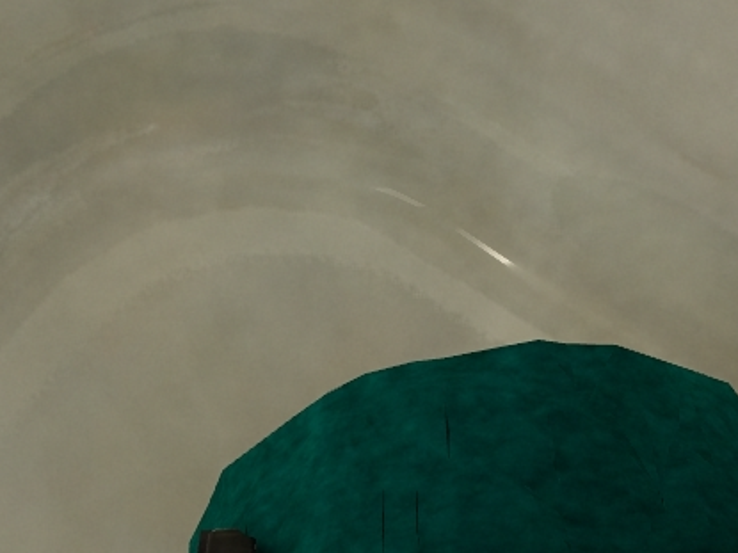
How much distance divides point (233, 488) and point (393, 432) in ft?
0.09

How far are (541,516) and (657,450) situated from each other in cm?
2.0

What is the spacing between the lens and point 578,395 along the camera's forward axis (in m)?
0.15

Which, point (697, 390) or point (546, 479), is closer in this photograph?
point (546, 479)

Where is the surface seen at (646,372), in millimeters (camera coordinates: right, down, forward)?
(36, 12, 160)

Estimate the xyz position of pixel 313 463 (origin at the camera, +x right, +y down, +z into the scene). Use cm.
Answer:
(-0.7, 2.4, 15.5)

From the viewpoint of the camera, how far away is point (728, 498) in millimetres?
145

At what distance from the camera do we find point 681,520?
0.14 m

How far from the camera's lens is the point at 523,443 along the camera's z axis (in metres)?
0.14

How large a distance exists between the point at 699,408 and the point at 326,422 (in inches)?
1.90

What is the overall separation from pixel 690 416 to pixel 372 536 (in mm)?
45

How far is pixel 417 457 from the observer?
14.8cm

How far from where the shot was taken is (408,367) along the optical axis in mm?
161

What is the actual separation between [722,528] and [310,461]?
5.0cm

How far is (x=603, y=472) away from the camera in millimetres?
143

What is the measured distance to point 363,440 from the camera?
15.3 cm

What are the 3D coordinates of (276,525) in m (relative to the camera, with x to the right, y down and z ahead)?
(-0.012, 0.031, 0.153)

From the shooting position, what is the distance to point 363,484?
14.7cm
